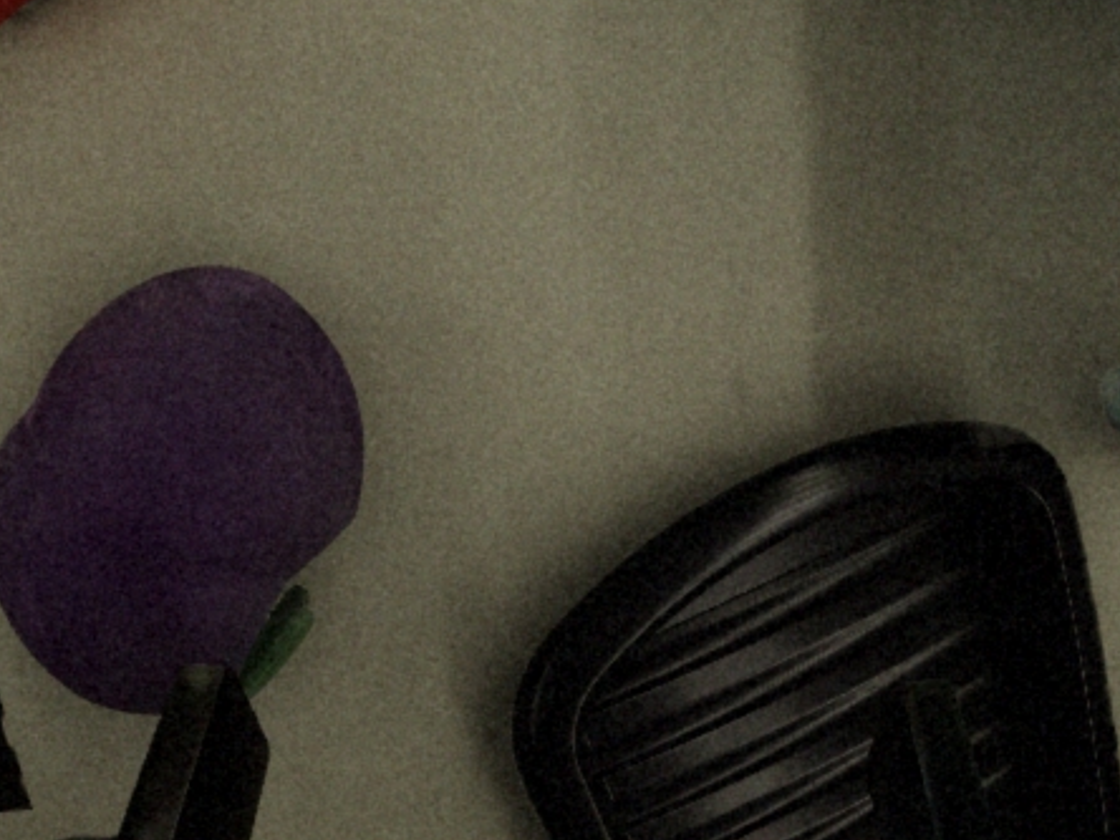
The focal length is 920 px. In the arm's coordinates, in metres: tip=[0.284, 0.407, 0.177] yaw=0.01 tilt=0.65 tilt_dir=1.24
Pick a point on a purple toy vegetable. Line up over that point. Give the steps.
Purple toy vegetable: pixel (122, 498)
Spot straight below the gripper: (480, 532)
Offset right in the image ≈ -0.065 m
Offset up in the image ≈ 0.017 m
Image right, in the arm's axes = (cos(yaw), sin(yaw)) = (cos(0.01), sin(0.01)) = (1.000, 0.010)
Image up, in the arm's axes = (-sin(yaw), cos(yaw)) = (-0.010, 1.000)
Move = offset right · image right + offset up · image up = -0.065 · (1.000, 0.010) + 0.017 · (-0.010, 1.000) = (-0.065, 0.016) m
Target = tip + move = (0.284, 0.407) + (-0.065, 0.016) = (0.219, 0.423) m
Length of the move = √((-0.065)² + 0.016²) = 0.067 m
Lined up already (within 0.02 m)? 0.067 ≥ 0.02, so no
